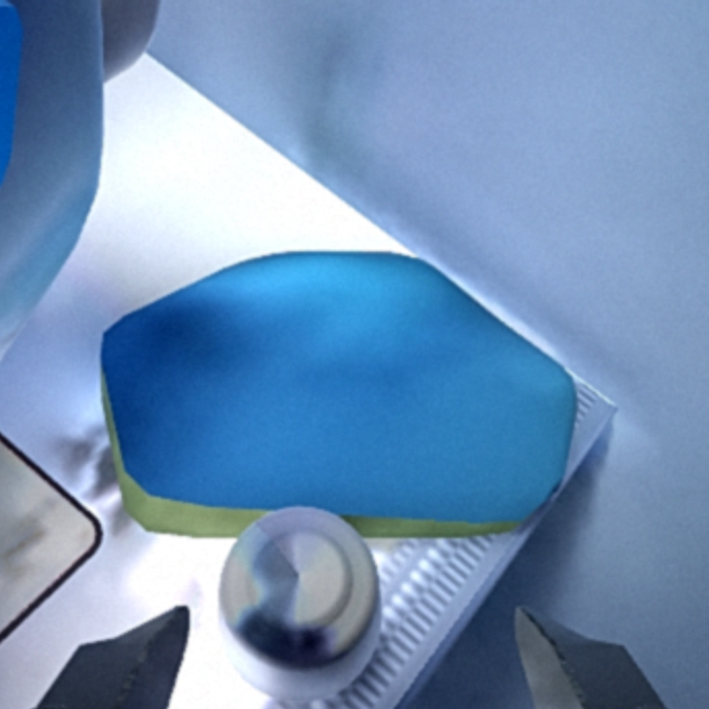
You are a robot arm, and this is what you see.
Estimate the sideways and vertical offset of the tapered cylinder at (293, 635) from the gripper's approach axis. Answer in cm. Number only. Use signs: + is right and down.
-1.6, 2.5
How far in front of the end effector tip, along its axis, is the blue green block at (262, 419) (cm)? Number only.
12.9
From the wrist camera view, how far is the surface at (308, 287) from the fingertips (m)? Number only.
0.192
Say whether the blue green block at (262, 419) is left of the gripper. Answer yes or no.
yes
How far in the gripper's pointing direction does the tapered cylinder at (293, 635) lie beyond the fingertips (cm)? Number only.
4.3
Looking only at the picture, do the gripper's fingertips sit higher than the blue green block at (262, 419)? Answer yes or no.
no
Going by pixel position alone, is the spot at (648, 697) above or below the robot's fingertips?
below
